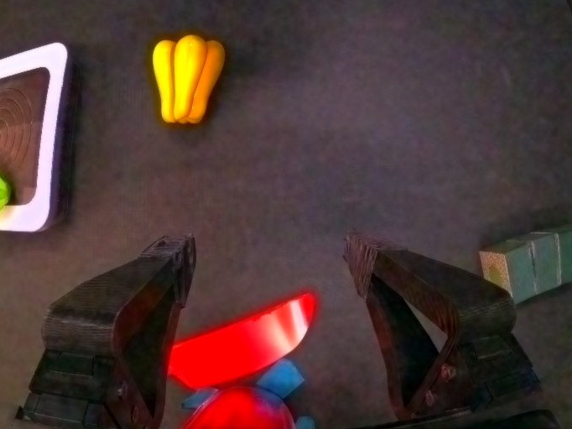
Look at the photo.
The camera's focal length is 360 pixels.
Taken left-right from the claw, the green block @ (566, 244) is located 21 cm right.
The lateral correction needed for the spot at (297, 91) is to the right.
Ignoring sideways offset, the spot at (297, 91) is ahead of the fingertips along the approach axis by 13 cm.
